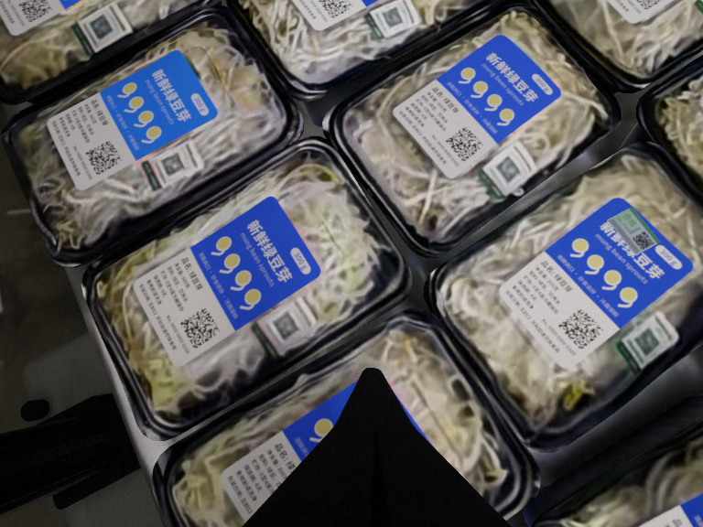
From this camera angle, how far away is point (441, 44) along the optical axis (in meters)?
0.281

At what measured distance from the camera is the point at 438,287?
24.5cm

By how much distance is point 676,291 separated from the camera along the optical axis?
0.772 feet

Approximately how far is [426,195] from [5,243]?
1330mm

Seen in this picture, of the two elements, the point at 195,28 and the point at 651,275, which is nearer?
the point at 651,275

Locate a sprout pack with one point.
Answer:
[211, 301]

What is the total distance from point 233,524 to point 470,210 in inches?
8.81

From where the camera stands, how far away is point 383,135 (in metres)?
0.256

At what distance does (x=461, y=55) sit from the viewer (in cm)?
27.1

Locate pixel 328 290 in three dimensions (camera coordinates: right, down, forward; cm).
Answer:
(-1.4, 1.6, 24.0)

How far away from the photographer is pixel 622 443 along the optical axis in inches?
10.70

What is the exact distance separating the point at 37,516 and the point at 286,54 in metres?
1.245

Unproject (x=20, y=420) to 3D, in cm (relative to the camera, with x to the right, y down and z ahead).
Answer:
(-83.5, 39.6, 101.5)

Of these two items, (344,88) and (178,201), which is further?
(344,88)

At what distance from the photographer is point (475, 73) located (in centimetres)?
26.6

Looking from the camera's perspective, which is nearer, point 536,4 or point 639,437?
point 639,437

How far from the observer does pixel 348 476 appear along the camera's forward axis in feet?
0.198

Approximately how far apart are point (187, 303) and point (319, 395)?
94mm
